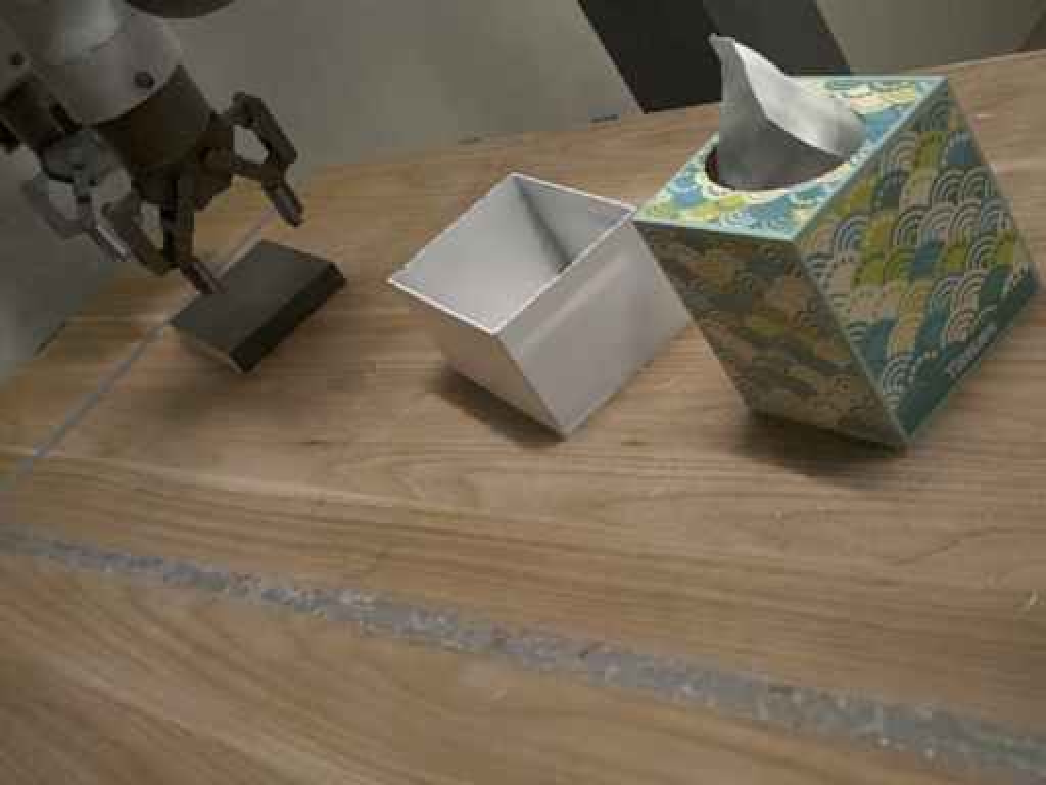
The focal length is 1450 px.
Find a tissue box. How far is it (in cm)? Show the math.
Pixel: (899, 254)
Edges: (710, 348), (992, 172)
Size in the image = sqrt((992 - 710)^2 + (348 - 172)^2) = 332 px
Physical size ≈ 15.5 cm
Distance from the camera = focal length * physical size / size in the image = 1450 * 15.5 / 332 = 67.7 cm
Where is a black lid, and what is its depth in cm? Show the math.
Pixel: (305, 281)
Edges: (203, 351), (310, 254)
Size in the image = sqrt((310 - 203)^2 + (351 - 254)^2) = 144 px
Physical size ≈ 11.9 cm
Distance from the camera = focal length * physical size / size in the image = 1450 * 11.9 / 144 = 119.8 cm
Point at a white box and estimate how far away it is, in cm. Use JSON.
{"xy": [589, 301], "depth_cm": 81.3}
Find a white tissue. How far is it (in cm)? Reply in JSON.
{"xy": [758, 144], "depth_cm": 70.0}
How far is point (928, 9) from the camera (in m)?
2.51
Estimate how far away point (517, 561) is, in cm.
76.6
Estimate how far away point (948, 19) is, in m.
2.55
